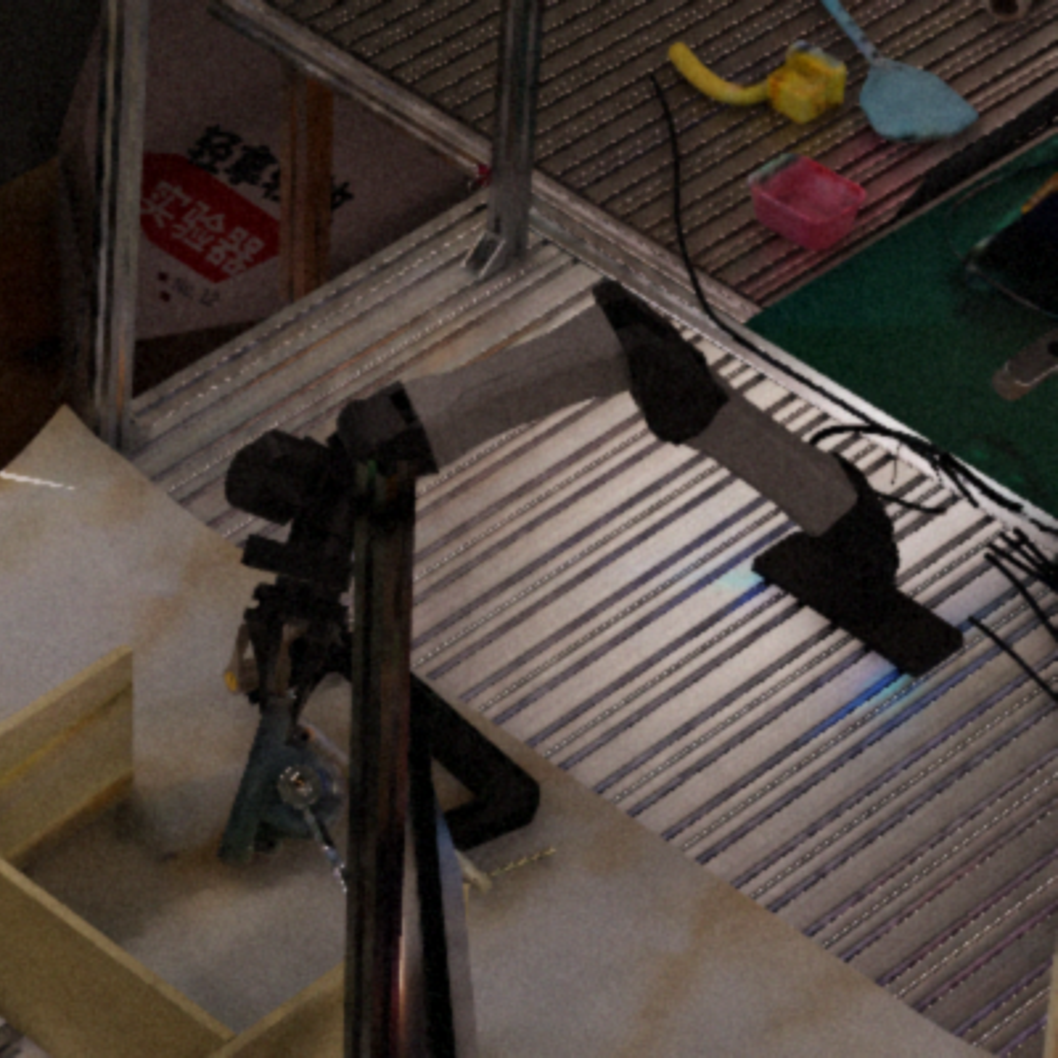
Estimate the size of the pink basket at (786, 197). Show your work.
Real span: about 11.1 cm
Edges: (750, 174), (851, 225)
Span in pixels = sqrt((851 - 750)^2 + (225 - 174)^2) = 113 px
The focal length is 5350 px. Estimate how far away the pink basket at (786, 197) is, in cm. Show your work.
Distance = focal length * real span / span in pixels = 5350 * 11.1 / 113 = 525.5 cm
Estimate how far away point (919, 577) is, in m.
4.804
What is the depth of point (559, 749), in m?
4.633
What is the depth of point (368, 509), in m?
3.608
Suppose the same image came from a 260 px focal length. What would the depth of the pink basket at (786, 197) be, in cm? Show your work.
Distance = focal length * real span / span in pixels = 260 * 11.1 / 113 = 25.5 cm
